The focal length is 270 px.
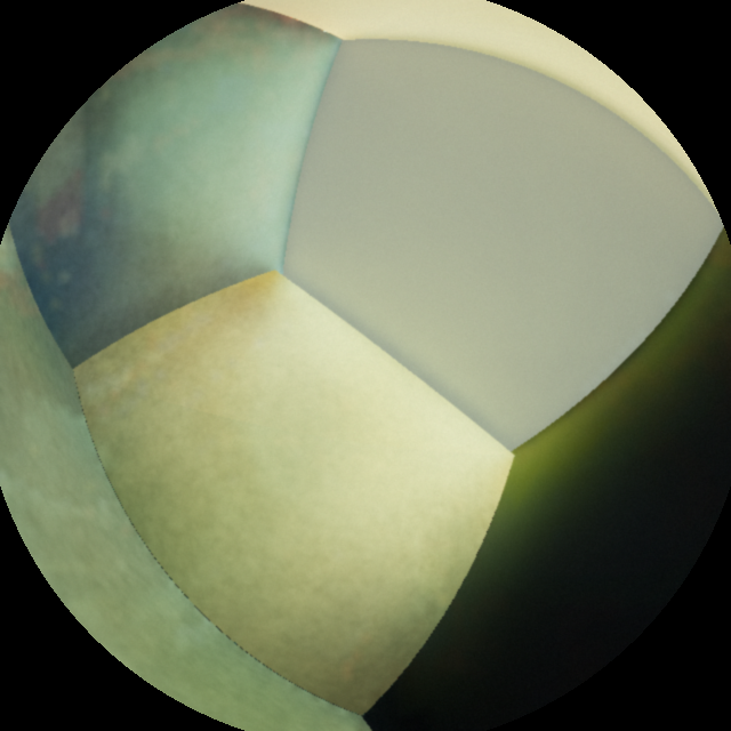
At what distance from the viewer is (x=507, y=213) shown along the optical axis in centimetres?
13.6

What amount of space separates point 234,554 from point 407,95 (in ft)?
1.046

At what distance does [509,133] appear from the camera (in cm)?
10.4

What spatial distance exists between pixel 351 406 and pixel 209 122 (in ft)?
0.800

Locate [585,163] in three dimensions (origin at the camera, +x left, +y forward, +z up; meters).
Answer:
(-0.133, 0.086, 0.122)

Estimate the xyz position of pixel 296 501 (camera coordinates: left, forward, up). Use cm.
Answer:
(4.1, 13.9, -8.1)

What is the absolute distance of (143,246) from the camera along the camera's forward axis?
0.137 meters

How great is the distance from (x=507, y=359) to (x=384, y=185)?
168 millimetres

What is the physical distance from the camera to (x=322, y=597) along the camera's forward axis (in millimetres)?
105

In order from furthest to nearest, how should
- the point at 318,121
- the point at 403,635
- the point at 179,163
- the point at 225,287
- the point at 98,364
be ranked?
the point at 225,287 > the point at 318,121 > the point at 98,364 > the point at 179,163 > the point at 403,635

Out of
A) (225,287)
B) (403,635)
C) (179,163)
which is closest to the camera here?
(403,635)

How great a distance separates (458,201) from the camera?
152mm

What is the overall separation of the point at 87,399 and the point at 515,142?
347mm

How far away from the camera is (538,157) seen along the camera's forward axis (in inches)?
4.05

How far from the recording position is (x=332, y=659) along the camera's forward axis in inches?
3.10

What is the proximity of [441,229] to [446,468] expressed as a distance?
17.8 cm

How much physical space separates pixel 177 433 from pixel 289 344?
0.381 feet

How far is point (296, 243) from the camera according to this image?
0.856 feet

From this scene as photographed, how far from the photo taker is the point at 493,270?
163 mm

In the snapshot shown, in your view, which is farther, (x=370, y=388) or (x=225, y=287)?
(x=225, y=287)

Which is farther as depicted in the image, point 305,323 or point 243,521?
point 305,323

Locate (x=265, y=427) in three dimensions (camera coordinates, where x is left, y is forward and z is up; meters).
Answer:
(0.066, 0.164, -0.041)

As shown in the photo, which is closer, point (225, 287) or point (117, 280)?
point (117, 280)
